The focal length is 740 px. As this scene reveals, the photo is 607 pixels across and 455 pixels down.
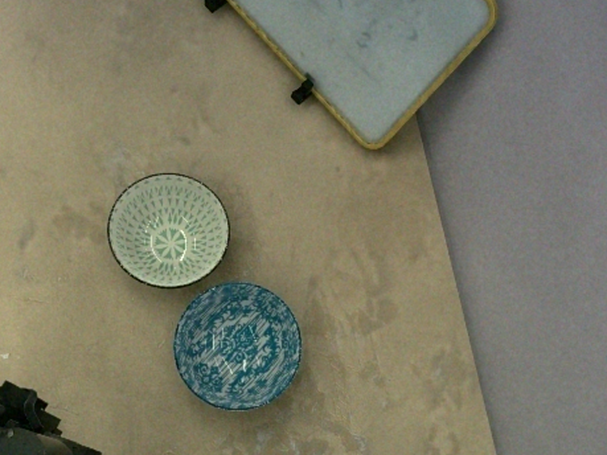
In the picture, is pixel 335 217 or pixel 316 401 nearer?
pixel 316 401

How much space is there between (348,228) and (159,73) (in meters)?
0.271

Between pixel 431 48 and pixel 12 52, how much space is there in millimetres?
448

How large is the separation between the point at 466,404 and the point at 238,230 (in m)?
0.302

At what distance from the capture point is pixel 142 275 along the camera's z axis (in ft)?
2.358

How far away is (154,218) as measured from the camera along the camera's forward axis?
765 mm

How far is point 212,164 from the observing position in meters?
0.806

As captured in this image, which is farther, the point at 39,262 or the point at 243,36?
the point at 243,36

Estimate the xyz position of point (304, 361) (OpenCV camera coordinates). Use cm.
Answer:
(0.1, 13.9, 76.3)

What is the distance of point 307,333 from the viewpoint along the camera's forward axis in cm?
77.2

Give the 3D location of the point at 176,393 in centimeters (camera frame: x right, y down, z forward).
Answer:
(-12.7, 16.6, 73.5)

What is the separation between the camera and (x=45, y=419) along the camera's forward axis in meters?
0.588

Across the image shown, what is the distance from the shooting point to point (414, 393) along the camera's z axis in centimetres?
77.2

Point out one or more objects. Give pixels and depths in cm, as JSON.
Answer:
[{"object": "pale green patterned bowl", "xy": [158, 220], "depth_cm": 76.6}, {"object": "whiteboard", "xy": [376, 57], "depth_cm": 77.1}, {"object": "blue patterned bowl", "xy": [236, 330], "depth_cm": 73.5}]

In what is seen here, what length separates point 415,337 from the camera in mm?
788

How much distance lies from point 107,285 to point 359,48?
35.7cm

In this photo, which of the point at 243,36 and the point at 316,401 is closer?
the point at 316,401

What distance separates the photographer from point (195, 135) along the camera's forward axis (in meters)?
0.812
